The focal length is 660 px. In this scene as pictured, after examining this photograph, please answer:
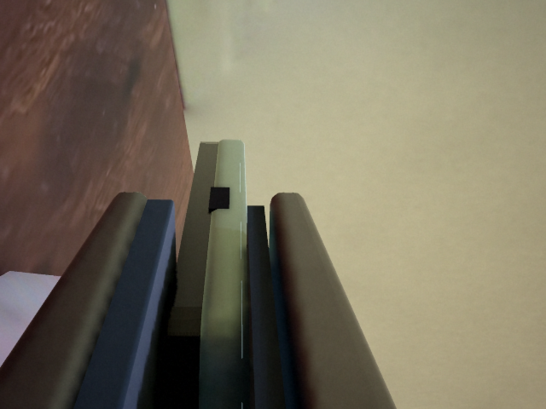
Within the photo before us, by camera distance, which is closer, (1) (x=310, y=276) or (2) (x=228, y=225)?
(1) (x=310, y=276)

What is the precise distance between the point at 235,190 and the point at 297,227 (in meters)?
0.030

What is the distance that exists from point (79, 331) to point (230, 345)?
0.055 ft

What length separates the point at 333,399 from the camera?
0.041 m

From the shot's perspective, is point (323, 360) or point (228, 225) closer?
point (323, 360)

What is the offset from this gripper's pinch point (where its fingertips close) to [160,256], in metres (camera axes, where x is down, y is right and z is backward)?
(-0.004, -0.003, 0.018)

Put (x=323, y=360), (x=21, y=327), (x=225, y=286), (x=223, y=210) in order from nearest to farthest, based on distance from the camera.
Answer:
(x=323, y=360) → (x=225, y=286) → (x=223, y=210) → (x=21, y=327)

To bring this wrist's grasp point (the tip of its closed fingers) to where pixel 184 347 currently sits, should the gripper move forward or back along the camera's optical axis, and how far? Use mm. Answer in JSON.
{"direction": "back", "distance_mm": 19}

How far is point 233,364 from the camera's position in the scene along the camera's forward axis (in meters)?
0.060

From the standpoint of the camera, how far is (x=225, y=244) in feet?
0.256

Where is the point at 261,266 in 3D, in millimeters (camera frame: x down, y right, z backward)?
(6, -1, -62)

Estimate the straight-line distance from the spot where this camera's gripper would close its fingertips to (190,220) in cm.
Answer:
0.9

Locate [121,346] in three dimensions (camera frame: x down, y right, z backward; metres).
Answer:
(0.010, -0.011, -0.048)

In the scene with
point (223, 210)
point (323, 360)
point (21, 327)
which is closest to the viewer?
point (323, 360)

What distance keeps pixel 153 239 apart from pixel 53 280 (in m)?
0.194

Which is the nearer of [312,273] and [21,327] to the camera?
[312,273]

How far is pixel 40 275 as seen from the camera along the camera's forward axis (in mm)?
249

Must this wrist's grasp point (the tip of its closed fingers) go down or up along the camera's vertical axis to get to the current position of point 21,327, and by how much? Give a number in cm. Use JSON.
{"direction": "down", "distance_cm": 2.9}

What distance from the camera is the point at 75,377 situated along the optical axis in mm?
44

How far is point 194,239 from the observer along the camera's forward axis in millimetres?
80

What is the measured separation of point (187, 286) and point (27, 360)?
0.084ft

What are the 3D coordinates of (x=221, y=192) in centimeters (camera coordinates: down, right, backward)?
(-0.2, -0.7, -9.4)

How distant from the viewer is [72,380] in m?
0.043

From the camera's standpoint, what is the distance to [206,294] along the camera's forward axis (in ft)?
0.220

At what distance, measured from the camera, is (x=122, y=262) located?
6.0cm
